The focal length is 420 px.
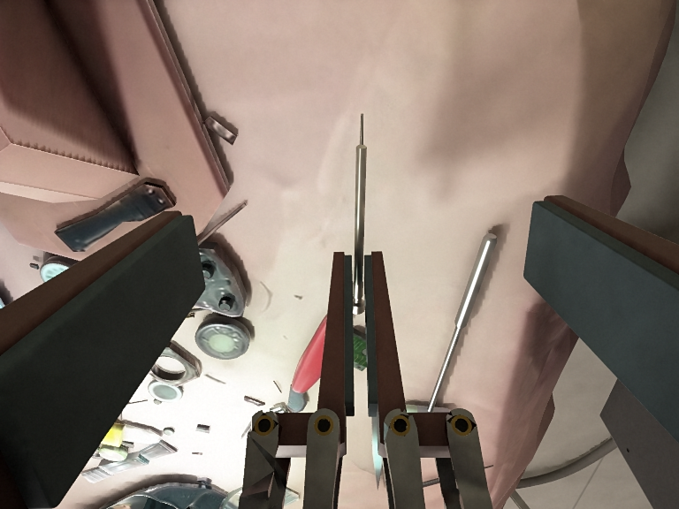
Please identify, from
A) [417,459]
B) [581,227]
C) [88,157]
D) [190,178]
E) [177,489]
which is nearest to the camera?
[581,227]

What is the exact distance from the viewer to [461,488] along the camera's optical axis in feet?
0.388

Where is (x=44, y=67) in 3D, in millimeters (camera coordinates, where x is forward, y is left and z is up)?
(154, 109, 69)

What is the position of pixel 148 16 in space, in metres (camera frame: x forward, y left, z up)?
(0.161, 0.074, 0.092)

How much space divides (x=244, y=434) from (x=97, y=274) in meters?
0.283

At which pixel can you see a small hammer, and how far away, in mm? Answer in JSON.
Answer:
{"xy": [475, 282], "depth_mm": 226}

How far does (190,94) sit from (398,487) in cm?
16.9

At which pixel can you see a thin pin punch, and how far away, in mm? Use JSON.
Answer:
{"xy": [356, 305], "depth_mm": 189}

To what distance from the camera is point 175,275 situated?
86 mm

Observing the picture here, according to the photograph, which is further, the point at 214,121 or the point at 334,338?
the point at 214,121

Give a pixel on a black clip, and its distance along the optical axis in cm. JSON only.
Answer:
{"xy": [80, 234], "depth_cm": 21.2}

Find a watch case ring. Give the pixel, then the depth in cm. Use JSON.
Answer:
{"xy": [171, 379], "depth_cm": 27.8}

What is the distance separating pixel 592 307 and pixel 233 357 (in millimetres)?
226

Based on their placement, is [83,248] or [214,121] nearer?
[214,121]

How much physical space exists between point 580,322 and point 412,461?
0.069 meters

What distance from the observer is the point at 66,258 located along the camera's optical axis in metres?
0.229

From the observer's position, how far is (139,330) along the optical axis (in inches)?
2.79

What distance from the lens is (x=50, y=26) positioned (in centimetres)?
16.0

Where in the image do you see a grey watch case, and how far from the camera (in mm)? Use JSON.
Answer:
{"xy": [232, 337], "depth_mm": 253}

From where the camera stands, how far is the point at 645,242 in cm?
6.7

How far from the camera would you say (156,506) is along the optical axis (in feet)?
1.157

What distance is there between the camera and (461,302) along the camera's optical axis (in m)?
0.239
